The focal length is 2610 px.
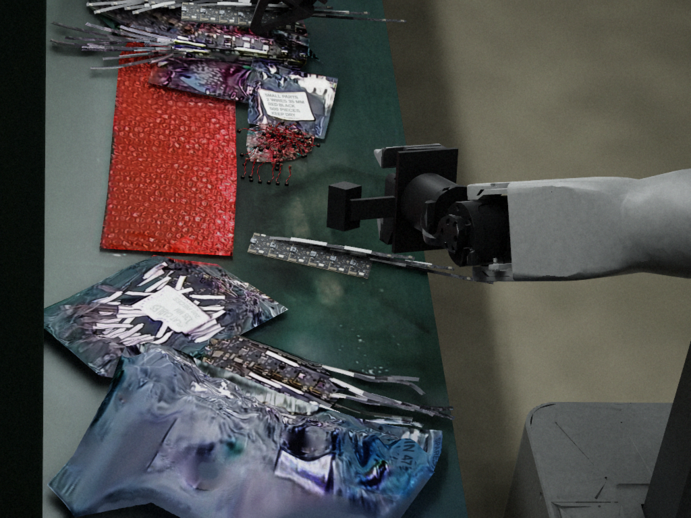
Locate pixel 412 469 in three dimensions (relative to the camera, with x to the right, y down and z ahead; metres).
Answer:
(0.066, 0.207, 2.558)

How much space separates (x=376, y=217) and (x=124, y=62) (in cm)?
64.8

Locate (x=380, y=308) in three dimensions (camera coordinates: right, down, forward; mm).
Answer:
(38, 53, 2798)

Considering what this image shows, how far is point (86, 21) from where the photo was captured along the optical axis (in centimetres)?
313.8

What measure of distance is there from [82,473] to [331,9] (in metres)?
0.911

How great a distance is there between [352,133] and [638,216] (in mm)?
749

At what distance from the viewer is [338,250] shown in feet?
9.362

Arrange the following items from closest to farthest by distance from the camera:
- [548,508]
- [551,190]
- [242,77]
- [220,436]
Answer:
[551,190] → [220,436] → [242,77] → [548,508]

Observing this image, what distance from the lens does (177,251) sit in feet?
9.242

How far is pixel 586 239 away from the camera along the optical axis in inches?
93.09

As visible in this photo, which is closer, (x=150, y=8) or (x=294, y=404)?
(x=294, y=404)

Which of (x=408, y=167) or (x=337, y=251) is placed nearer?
(x=408, y=167)

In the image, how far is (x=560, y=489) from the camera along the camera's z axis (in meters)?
3.326

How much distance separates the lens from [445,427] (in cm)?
266.6

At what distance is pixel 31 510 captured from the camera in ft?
4.275

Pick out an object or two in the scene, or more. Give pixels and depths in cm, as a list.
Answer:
- black circuit board strip [189,13]: 307.6 cm

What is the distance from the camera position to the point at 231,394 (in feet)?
8.565

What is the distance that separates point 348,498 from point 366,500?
19mm
